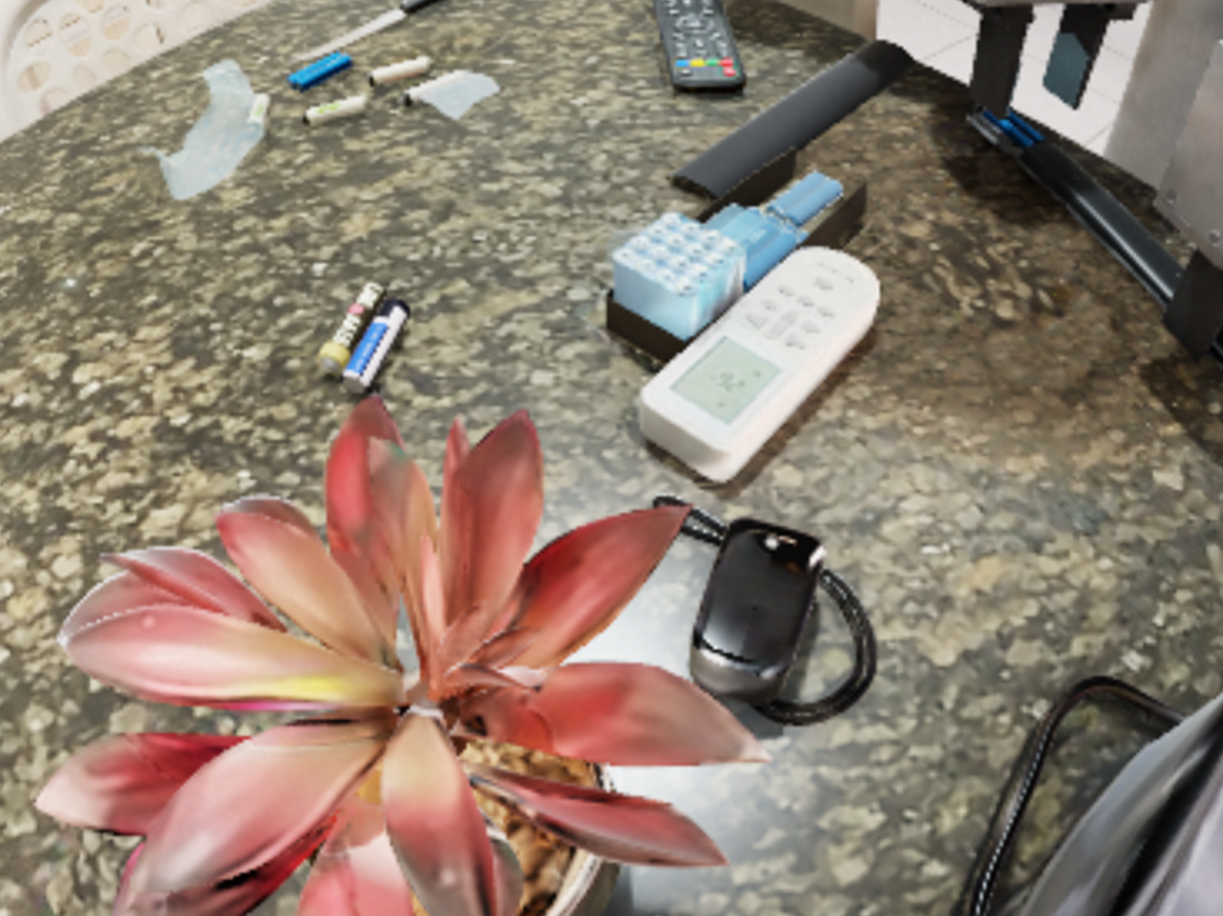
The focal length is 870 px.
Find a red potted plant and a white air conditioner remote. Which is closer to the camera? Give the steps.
Red potted plant: at (434, 784), depth: about 12.5 cm
White air conditioner remote: at (758, 398), depth: about 32.7 cm
Depths: 12.5 < 32.7
Closer to the camera: red potted plant
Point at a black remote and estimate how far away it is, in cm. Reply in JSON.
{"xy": [688, 28], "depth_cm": 53.1}
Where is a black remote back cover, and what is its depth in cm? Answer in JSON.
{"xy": [841, 88], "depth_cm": 49.0}
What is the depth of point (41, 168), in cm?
52.4
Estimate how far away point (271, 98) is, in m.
0.54
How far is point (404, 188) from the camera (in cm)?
46.0
